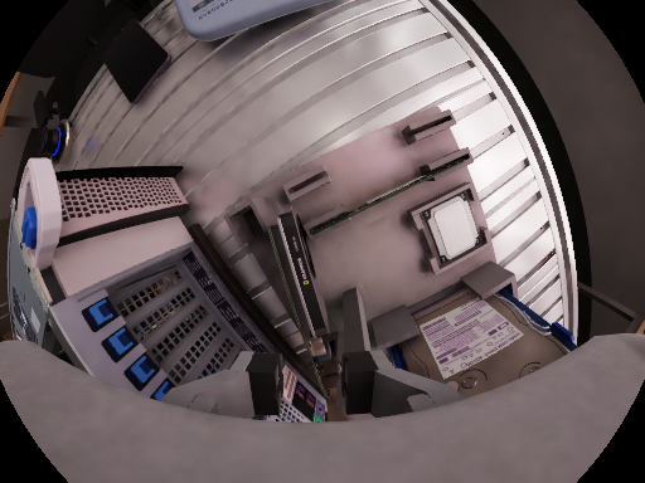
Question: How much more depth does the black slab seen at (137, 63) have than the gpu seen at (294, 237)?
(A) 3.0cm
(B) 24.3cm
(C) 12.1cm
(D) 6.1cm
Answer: A

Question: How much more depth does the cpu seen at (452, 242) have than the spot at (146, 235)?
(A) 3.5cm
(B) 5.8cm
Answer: A

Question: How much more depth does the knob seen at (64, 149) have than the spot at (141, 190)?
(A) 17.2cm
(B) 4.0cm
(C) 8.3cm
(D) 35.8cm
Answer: B

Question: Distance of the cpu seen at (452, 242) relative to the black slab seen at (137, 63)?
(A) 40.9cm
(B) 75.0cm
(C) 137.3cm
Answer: A

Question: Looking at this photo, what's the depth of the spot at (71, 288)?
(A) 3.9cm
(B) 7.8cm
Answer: B

